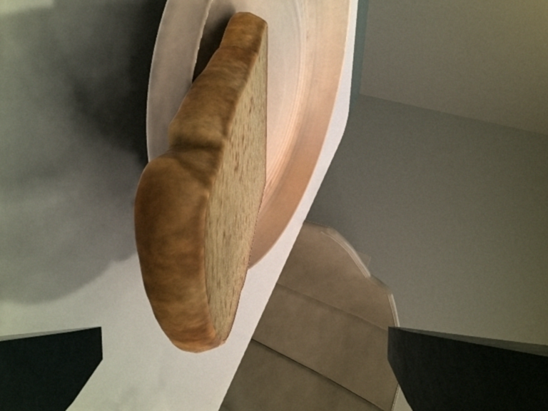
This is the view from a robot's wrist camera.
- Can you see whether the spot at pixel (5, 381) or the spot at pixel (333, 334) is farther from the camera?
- the spot at pixel (333, 334)
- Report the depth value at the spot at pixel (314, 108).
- 12.7 in
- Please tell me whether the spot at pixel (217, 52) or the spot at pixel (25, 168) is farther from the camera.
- the spot at pixel (217, 52)
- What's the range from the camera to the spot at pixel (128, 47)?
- 5.5 in
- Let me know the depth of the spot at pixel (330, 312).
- 27.9 in
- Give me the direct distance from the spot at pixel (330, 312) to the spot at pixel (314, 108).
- 19.9 in
